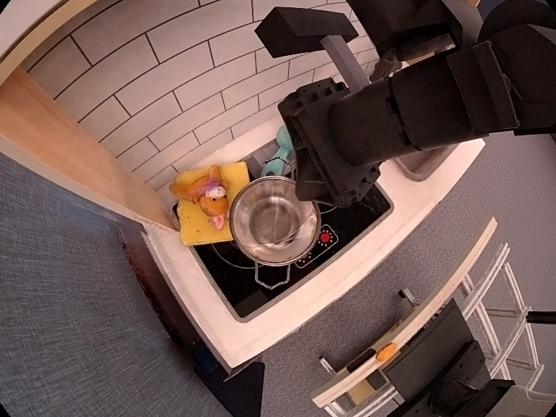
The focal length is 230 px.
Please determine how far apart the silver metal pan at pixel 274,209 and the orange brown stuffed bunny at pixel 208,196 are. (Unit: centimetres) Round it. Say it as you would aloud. Eight centimetres
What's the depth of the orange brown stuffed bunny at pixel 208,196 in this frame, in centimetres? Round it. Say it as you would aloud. Twenty-eight centimetres
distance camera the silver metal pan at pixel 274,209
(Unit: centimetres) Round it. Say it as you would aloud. Twenty-eight centimetres
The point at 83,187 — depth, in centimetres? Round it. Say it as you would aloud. Twelve centimetres
